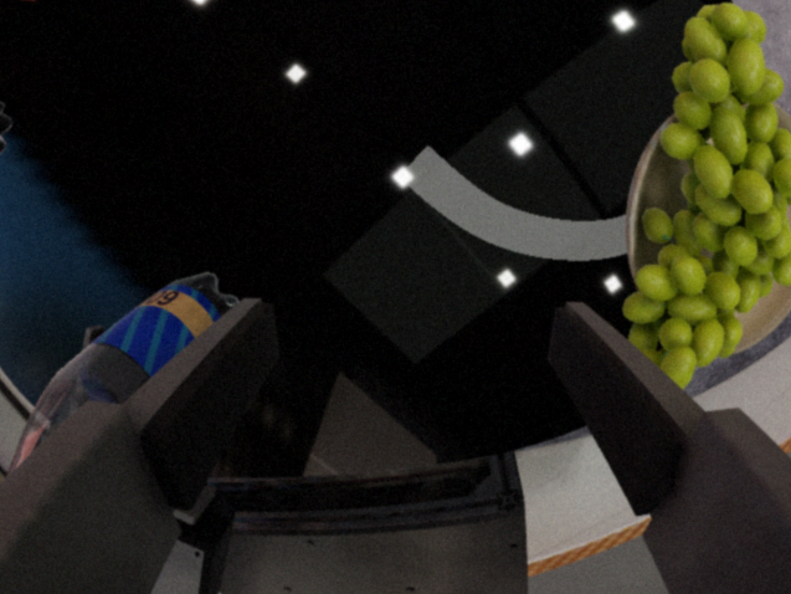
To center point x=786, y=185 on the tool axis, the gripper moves 18.4 cm right and 4.9 cm up.
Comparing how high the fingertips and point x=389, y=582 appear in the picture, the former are higher.
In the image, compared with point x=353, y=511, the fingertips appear higher.
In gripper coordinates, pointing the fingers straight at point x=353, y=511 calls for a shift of 6.4 cm left and 34.2 cm down.
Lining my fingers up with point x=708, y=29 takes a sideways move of 13.9 cm right.
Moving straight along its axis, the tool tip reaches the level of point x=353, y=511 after 24.3 cm.
